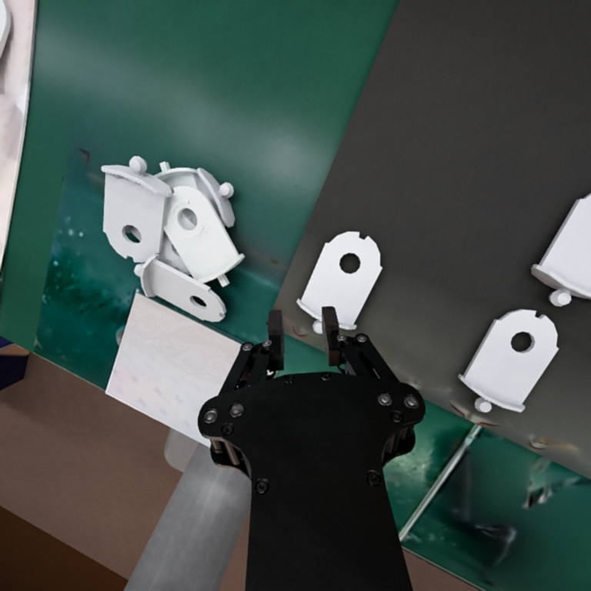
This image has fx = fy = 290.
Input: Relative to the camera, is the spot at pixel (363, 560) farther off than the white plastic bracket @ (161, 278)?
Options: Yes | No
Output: No
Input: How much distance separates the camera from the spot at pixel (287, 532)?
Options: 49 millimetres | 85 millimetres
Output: 85 millimetres
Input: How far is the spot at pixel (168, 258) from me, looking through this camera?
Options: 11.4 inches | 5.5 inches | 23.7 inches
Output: 11.4 inches
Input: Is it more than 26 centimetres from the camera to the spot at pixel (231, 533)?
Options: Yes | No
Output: Yes
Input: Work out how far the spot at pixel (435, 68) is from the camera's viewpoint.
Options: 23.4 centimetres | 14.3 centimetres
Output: 23.4 centimetres
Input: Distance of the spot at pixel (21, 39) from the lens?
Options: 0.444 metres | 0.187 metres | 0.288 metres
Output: 0.288 metres
